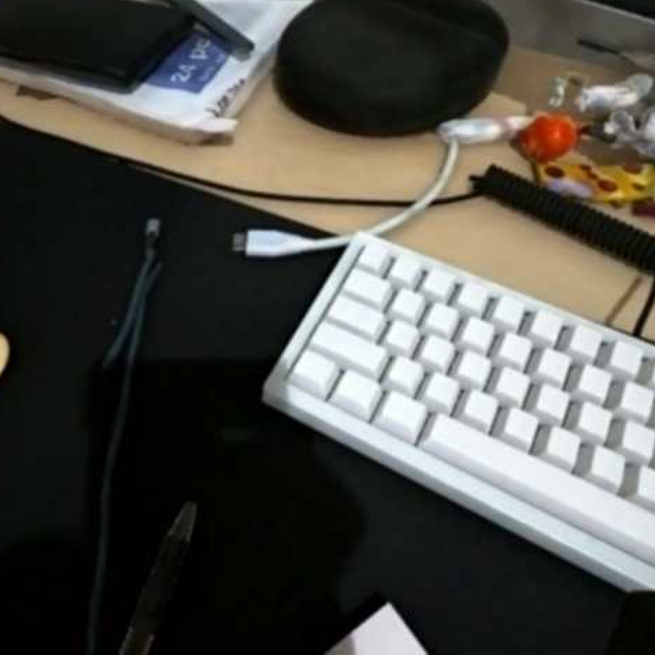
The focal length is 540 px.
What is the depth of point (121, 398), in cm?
28.3
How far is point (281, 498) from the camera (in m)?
0.259
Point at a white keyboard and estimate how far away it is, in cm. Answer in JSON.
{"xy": [501, 370], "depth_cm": 26.6}
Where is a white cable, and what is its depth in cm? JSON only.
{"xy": [276, 245], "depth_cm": 34.9}
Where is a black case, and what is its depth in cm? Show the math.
Position in the image: (395, 43)
Endpoints: (275, 62), (504, 62)
Apparent span = 504 - 275 = 229 px
Real span ~ 18.5 cm
Depth = focal length * real span / apparent span = 540 * 18.5 / 229 = 43.6 cm
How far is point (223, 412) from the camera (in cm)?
28.6
